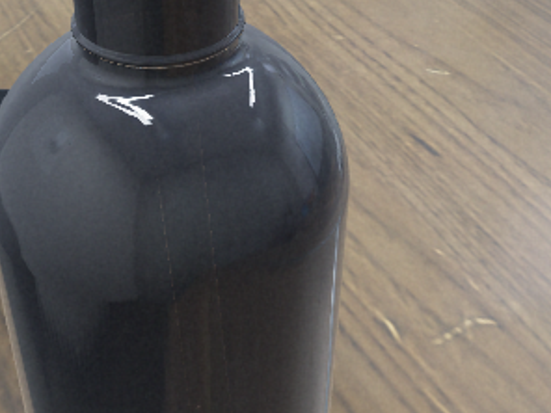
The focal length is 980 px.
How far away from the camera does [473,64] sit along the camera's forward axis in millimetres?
378

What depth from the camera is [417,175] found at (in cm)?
32.2

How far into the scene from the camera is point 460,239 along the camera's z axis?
29.8 cm

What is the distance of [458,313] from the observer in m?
0.27
